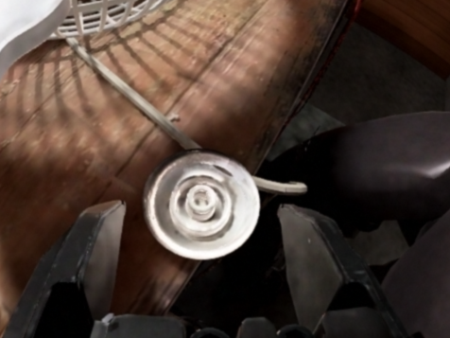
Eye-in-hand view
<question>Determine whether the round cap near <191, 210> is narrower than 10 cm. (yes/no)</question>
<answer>Yes</answer>
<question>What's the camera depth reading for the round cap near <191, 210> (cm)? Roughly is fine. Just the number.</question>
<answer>12</answer>
